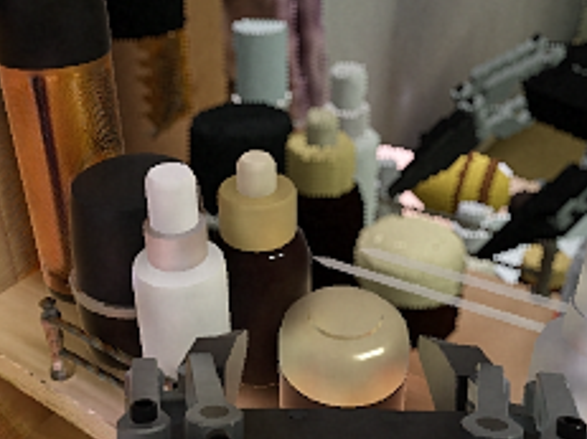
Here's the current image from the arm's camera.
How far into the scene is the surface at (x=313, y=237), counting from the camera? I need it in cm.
28.0 cm
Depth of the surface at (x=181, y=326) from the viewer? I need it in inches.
8.9 in
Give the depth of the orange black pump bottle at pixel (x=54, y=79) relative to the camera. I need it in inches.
10.2 in
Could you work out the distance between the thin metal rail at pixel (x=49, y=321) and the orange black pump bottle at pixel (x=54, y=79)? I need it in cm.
10.0 cm
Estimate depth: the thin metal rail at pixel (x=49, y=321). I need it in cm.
26.4 cm
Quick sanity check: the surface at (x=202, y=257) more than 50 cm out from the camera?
nope
